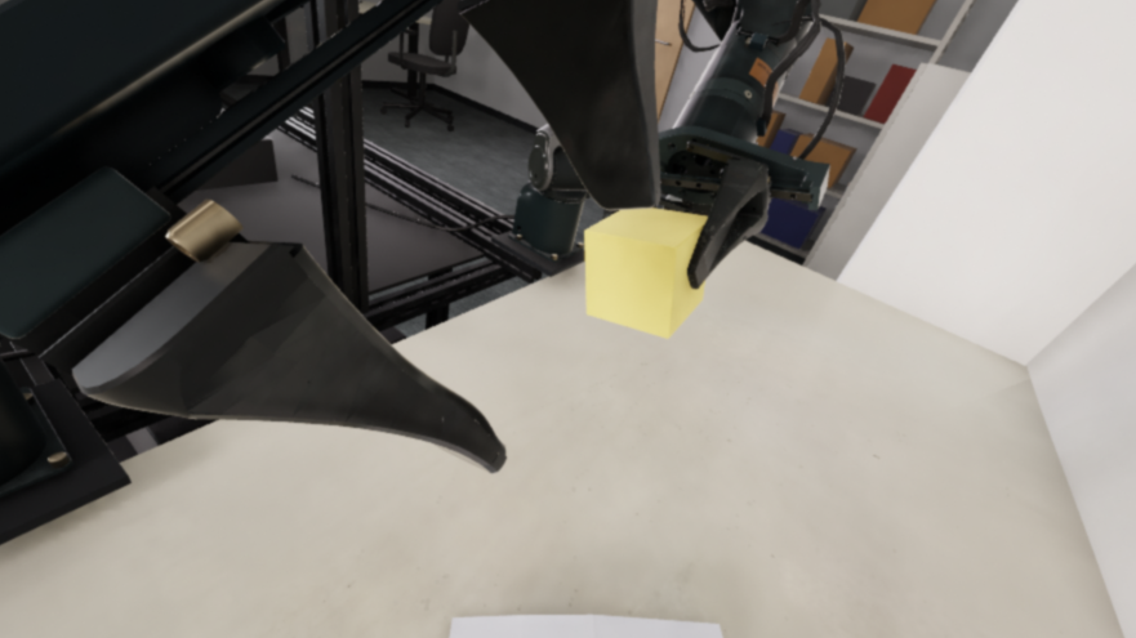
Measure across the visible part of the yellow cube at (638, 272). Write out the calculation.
Physical size ≈ 6.3 cm
Edge pixels: (585, 270), (686, 274)
Apparent size = √((686 - 585)² + (274 - 270)²) = 101 px
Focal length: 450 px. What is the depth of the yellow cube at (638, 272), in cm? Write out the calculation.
Distance from the camera = focal length × physical size / apparent size = 450 × 6.3 / 101 = 28.1 cm
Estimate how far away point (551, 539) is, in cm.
35.9
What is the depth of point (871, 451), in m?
0.534
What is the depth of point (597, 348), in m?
0.578
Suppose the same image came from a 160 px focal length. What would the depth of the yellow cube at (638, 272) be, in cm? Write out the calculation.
Distance from the camera = focal length × physical size / apparent size = 160 × 6.3 / 101 = 10.0 cm
